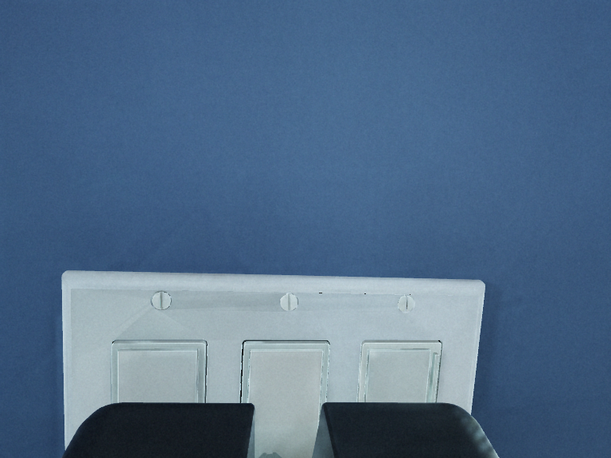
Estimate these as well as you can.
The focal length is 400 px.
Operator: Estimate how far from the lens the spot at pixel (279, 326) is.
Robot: About 15.0 cm
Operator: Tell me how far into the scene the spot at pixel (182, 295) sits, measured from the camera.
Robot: About 14.4 cm
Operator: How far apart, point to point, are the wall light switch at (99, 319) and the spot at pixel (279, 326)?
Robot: About 6.4 cm
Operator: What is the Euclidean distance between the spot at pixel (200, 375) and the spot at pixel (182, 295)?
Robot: About 3.1 cm
